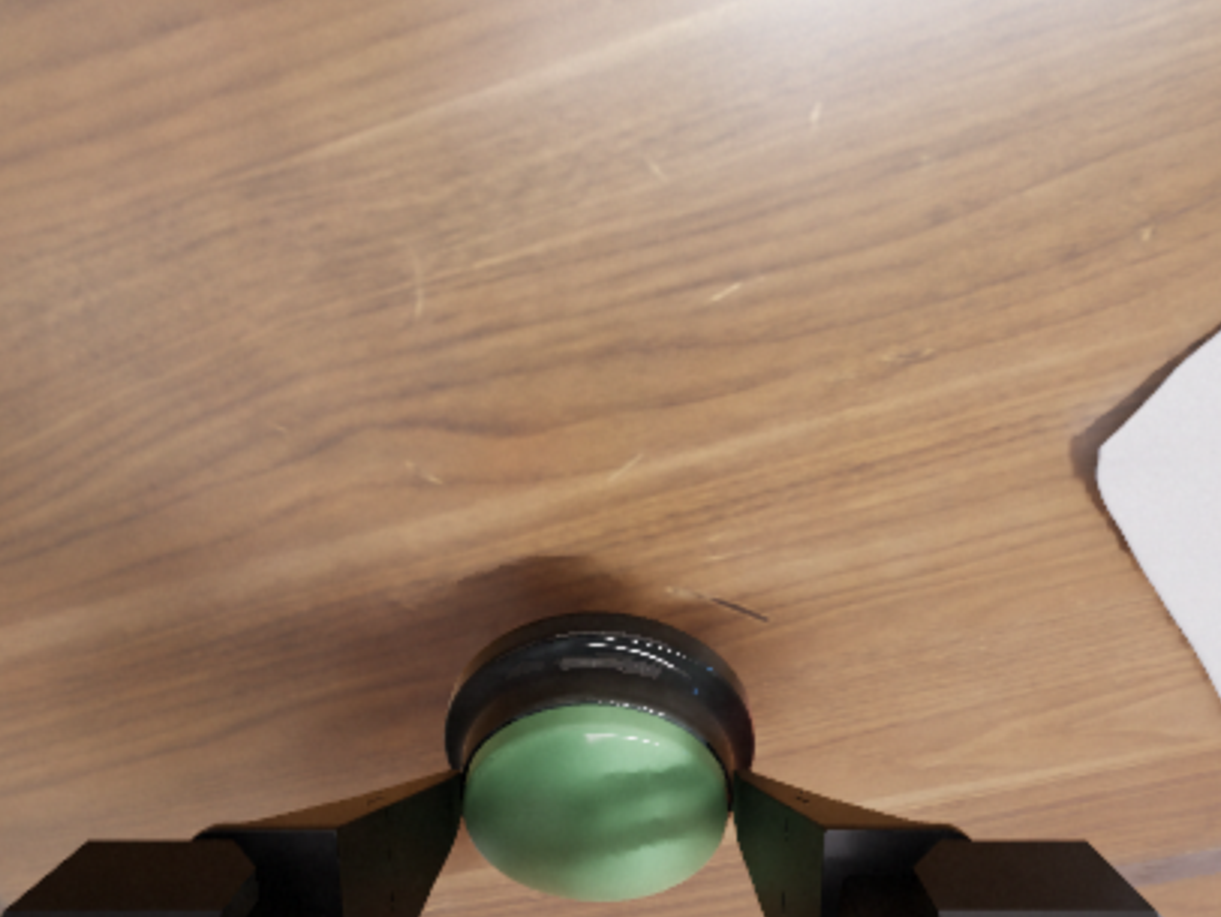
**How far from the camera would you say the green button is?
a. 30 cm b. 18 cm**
b

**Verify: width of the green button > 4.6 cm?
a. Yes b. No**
a

